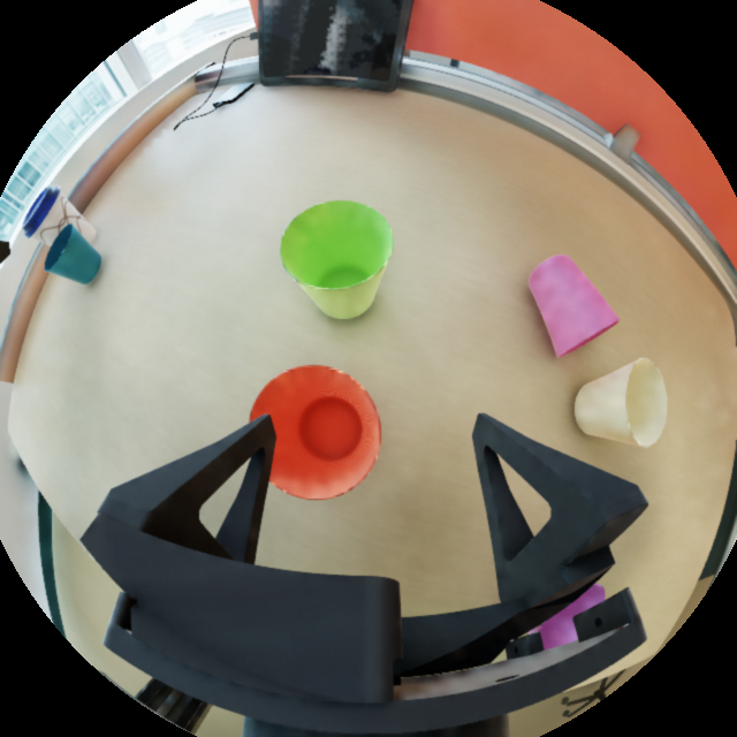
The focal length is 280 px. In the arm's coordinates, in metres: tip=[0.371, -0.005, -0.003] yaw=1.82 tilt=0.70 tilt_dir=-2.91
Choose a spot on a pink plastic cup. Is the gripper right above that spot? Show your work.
Pink plastic cup: pixel (584, 318)
Going straight down, the gripper lands at: (372, 424)
Offset right in the image ~ 0.182 m
Offset up in the image ~ 0.080 m
Image right, in the arm's axes = (cos(yaw), sin(yaw)) = (cos(1.82), sin(1.82)) = (-0.247, 0.969)
Image up, in the arm's axes = (-sin(yaw), cos(yaw)) = (-0.969, -0.247)
Move = offset right * image right + offset up * image up = 0.182 * (-0.247, 0.969) + 0.080 * (-0.969, -0.247) = (-0.122, 0.157) m
Goal = tip + move = (0.371, -0.005) + (-0.122, 0.157) = (0.249, 0.152) m
Length of the move = sqrt((-0.122)**2 + 0.157**2) = 0.199 m
Lined up (within 0.02 m)? 0.199 >= 0.02, so no
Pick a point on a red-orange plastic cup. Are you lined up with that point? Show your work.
Red-orange plastic cup: pixel (313, 402)
Going straight down, the gripper lands at: (372, 424)
Offset right in the image ~ -0.048 m
Offset up in the image ~ 0.016 m
Image right, in the arm's axes = (cos(yaw), sin(yaw)) = (cos(1.82), sin(1.82)) = (-0.247, 0.969)
Image up, in the arm's axes = (-sin(yaw), cos(yaw)) = (-0.969, -0.247)
Move = offset right * image right + offset up * image up = -0.048 * (-0.247, 0.969) + 0.016 * (-0.969, -0.247) = (-0.004, -0.050) m
Goal = tip + move = (0.371, -0.005) + (-0.004, -0.050) = (0.367, -0.055) m
Length of the move = sqrt((-0.004)**2 + (-0.050)**2) = 0.050 m
Lined up (within 0.02 m)? 0.050 >= 0.02, so no
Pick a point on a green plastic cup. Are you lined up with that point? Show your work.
Green plastic cup: pixel (355, 247)
Going straight down, the gripper lands at: (372, 424)
Offset right in the image ~ -0.014 m
Offset up in the image ~ 0.146 m
Image right, in the arm's axes = (cos(yaw), sin(yaw)) = (cos(1.82), sin(1.82)) = (-0.247, 0.969)
Image up, in the arm's axes = (-sin(yaw), cos(yaw)) = (-0.969, -0.247)
Move = offset right * image right + offset up * image up = -0.014 * (-0.247, 0.969) + 0.146 * (-0.969, -0.247) = (-0.138, -0.050) m
Goal = tip + move = (0.371, -0.005) + (-0.138, -0.050) = (0.233, -0.055) m
Length of the move = sqrt((-0.138)**2 + (-0.050)**2) = 0.147 m
Lined up (within 0.02 m)? 0.147 >= 0.02, so no
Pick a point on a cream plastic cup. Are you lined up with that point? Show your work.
Cream plastic cup: pixel (614, 403)
Going straight down, the gripper lands at: (372, 424)
Offset right in the image ~ 0.200 m
Offset up in the image ~ 0.005 m
Image right, in the arm's axes = (cos(yaw), sin(yaw)) = (cos(1.82), sin(1.82)) = (-0.247, 0.969)
Image up, in the arm's axes = (-sin(yaw), cos(yaw)) = (-0.969, -0.247)
Move = offset right * image right + offset up * image up = 0.200 * (-0.247, 0.969) + 0.005 * (-0.969, -0.247) = (-0.054, 0.193) m
Goal = tip + move = (0.371, -0.005) + (-0.054, 0.193) = (0.317, 0.188) m
Length of the move = sqrt((-0.054)**2 + 0.193**2) = 0.200 m
Lined up (within 0.02 m)? 0.200 >= 0.02, so no
